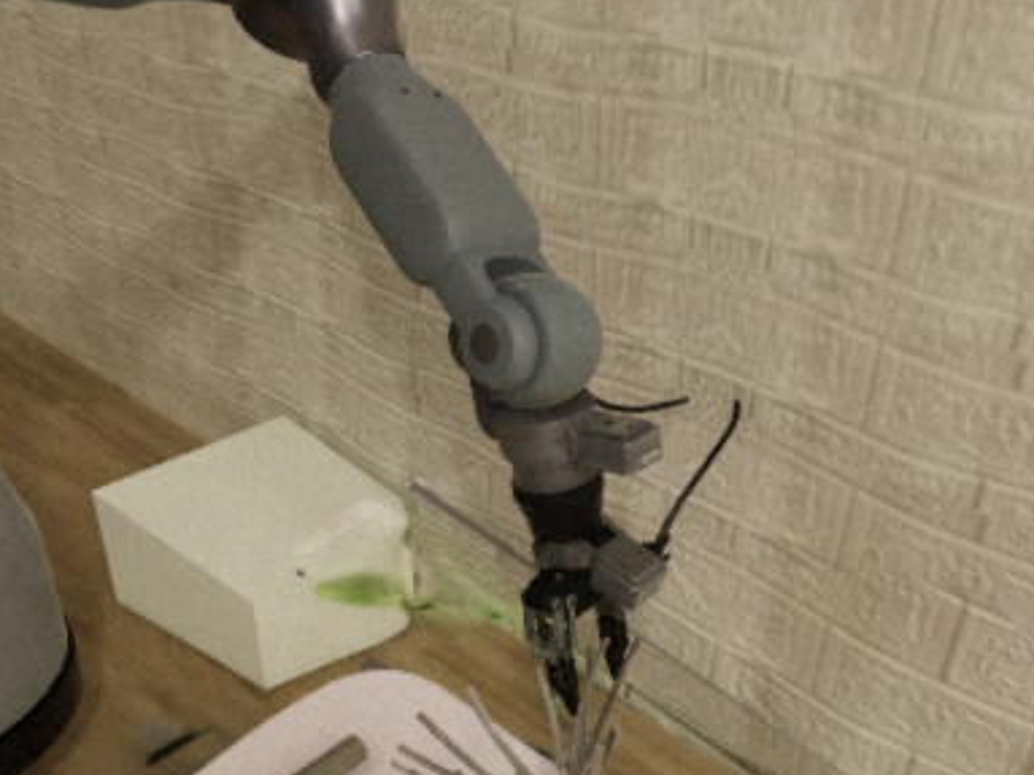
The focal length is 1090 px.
**Question:** Quick one: is the white box at (287, 552) under 15 centimeters wide?
A: Yes B: No
**Answer:** B

**Question:** what is distance of the white box at (287, 552) to the camera
A: 112.8 centimeters B: 243.4 centimeters C: 525.6 centimeters D: 52.2 centimeters
**Answer:** A

